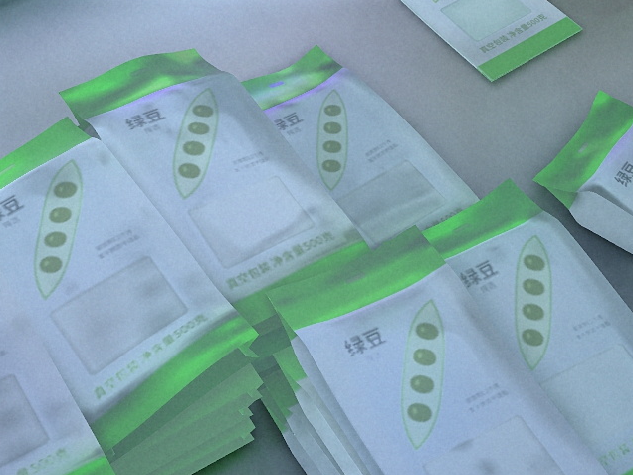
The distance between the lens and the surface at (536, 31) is 47.6 inches.
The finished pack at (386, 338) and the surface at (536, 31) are 20.1 inches apart.
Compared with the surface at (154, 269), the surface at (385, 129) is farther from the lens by 9.1 inches.
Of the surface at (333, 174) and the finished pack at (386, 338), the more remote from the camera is the surface at (333, 174).
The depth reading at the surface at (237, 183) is 35.3 inches.
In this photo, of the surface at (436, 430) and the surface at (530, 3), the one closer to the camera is the surface at (436, 430).
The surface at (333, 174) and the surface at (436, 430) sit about 12.5 inches from each other.
